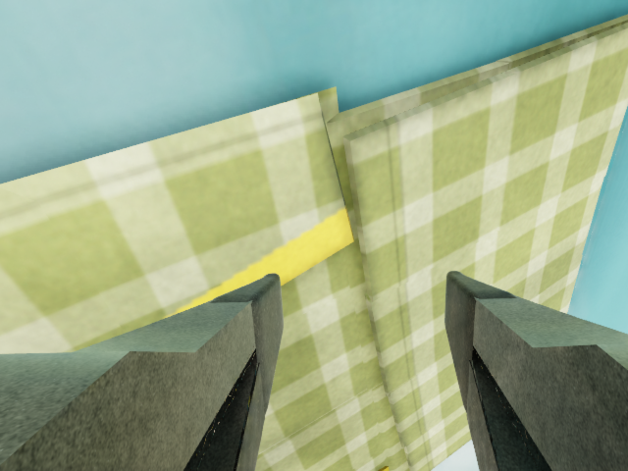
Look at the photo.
**Question:** how much the gripper must go left-right, up-down and front-back for touching the point at (223, 130)? (in cm) A rough figure will do.
**Answer:** left 4 / up 4 / forward 2

**Question:** Would you say the point at (399, 275) is left or right of the gripper?
**Answer:** right

**Question:** The point at (399, 275) is how far from the camera? (in cm) A rough figure will do. Digits only.
**Answer:** 19

